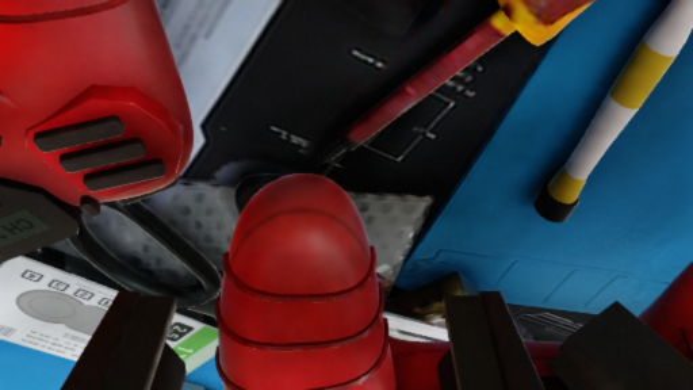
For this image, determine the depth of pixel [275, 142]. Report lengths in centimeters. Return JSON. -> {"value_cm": 25.5}
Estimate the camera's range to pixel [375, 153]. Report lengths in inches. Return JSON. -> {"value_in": 10.4}
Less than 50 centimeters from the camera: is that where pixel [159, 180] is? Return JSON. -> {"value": true}
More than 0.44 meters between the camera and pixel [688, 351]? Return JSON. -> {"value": false}
